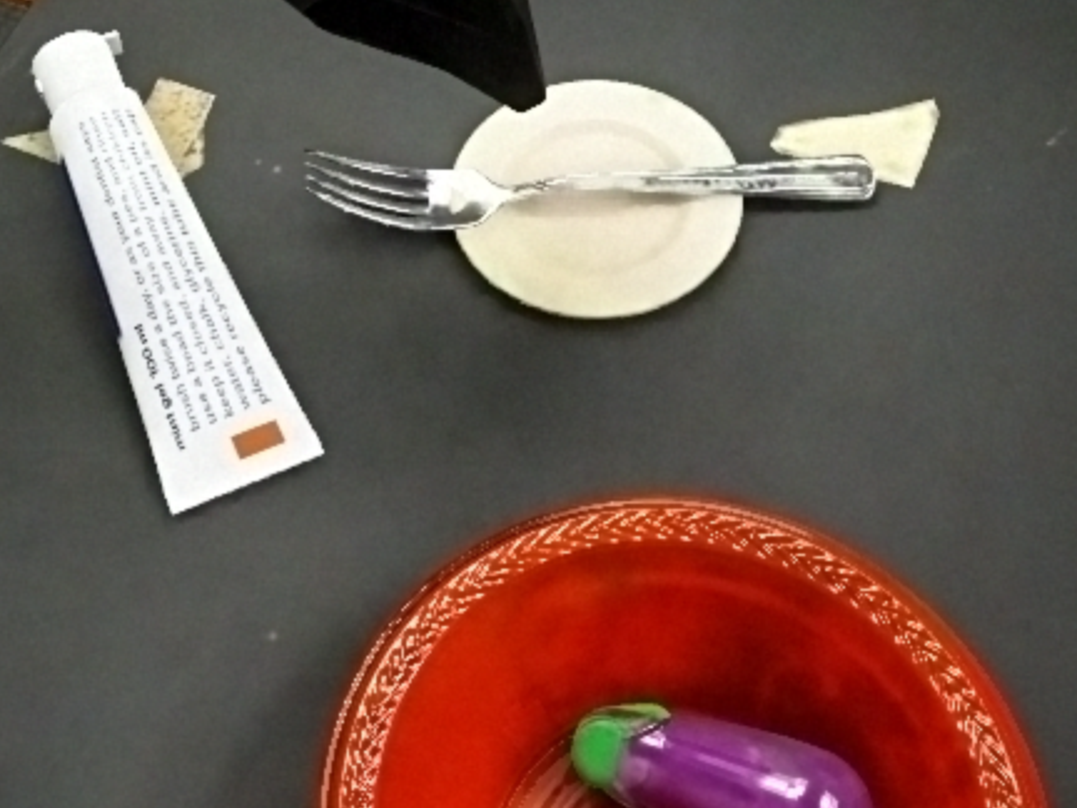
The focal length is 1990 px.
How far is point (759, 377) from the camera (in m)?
0.619
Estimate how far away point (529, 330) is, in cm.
63.9
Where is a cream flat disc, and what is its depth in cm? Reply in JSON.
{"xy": [659, 253], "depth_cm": 64.6}
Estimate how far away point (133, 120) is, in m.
0.673
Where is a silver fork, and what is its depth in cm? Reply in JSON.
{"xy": [853, 178], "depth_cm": 65.3}
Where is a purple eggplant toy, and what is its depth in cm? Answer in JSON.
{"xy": [769, 781], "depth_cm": 50.5}
